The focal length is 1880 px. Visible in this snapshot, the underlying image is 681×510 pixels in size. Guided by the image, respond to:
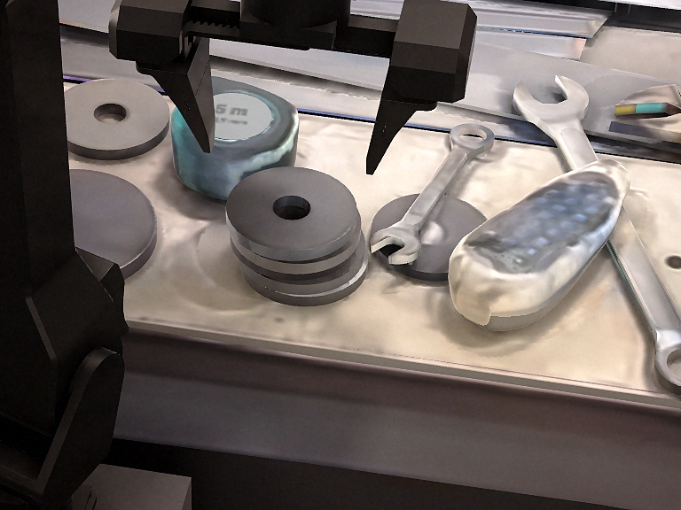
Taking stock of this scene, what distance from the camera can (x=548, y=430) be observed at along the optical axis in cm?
102.8

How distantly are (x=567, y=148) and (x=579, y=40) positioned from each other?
15.6cm

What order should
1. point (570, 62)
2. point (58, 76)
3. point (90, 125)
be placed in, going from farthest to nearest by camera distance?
1. point (570, 62)
2. point (90, 125)
3. point (58, 76)

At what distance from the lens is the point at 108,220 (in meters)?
1.093

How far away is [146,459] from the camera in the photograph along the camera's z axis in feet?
3.412

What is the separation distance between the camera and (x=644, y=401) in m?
1.023

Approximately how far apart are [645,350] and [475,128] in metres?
0.210

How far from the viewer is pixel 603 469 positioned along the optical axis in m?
1.016

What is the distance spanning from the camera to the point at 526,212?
3.546 feet

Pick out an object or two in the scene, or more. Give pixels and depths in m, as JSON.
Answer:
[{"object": "grey metal ring", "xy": [250, 228], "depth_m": 1.049}, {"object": "large silver wrench", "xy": [654, 317], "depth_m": 1.055}, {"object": "small silver wrench", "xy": [463, 150], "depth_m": 1.163}]

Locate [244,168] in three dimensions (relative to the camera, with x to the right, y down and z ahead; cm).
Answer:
(-5.6, -5.1, 110.3)

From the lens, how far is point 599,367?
1035mm

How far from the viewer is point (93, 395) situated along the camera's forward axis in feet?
2.719

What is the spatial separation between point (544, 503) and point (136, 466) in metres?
0.226

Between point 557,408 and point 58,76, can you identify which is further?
point 557,408

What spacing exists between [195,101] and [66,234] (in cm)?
21.4

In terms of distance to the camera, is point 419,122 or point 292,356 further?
point 419,122

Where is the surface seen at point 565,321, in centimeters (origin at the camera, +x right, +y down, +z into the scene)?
(12.7, 3.8, 106.1)
